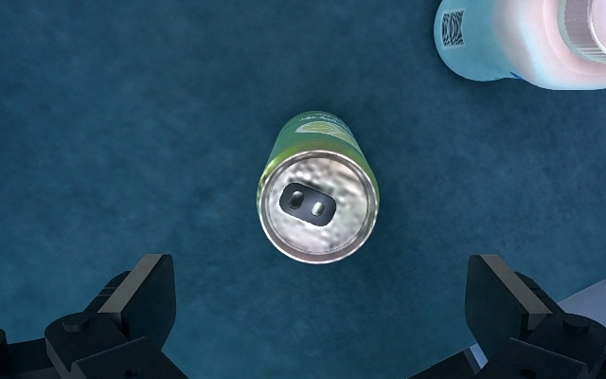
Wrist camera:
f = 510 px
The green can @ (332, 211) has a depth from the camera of 0.225 m.
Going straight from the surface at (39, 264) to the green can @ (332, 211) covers 0.272 m.
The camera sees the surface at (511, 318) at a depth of 0.115 m.
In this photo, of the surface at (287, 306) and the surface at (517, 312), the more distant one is the surface at (287, 306).
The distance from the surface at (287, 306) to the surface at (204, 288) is 0.065 m.
